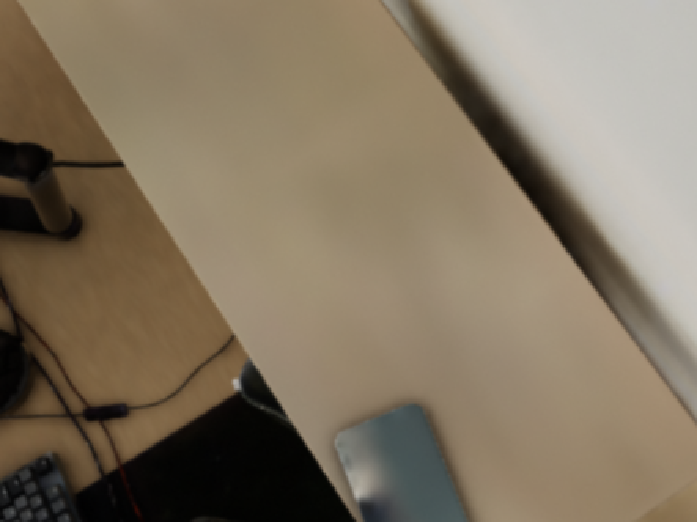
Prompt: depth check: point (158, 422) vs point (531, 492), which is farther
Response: point (158, 422)

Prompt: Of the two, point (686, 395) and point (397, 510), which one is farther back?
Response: point (686, 395)

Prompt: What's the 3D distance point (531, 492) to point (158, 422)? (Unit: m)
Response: 1.0 m

